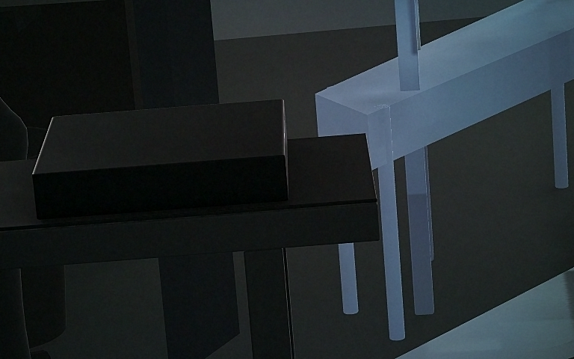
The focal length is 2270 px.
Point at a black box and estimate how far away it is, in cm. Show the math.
Position in the image: (119, 154)
Opposite edges: (33, 169), (287, 149)
Size in pixels = sqrt((287 - 33)^2 + (169 - 149)^2) = 255 px
True size ≈ 26.2 cm
Depth = focal length * true size / size in pixels = 2270 * 26.2 / 255 = 233.2 cm
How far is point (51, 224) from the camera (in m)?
2.32
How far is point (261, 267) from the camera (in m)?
2.33
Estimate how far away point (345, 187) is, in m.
2.36
